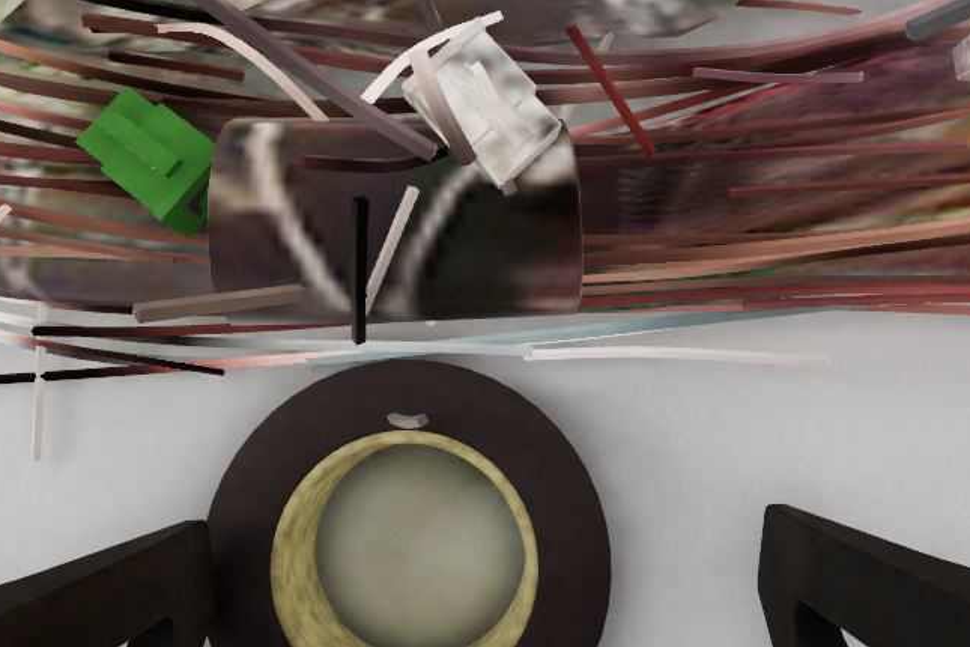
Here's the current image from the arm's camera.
| the green connector at x=157, y=140 from fingertips, gripper axes | Left 2 in, up 2 in and forward 1 in |
| fingertip-to-surface at x=185, y=211 lateral offset | Left 2 in |
| L/R of the surface at x=331, y=229 w.r.t. gripper | Left |
| forward distance from fingertips along the gripper's pointing direction to the surface at x=185, y=211 | 1 in |
| the surface at x=331, y=229 depth from viewpoint | 4 in |
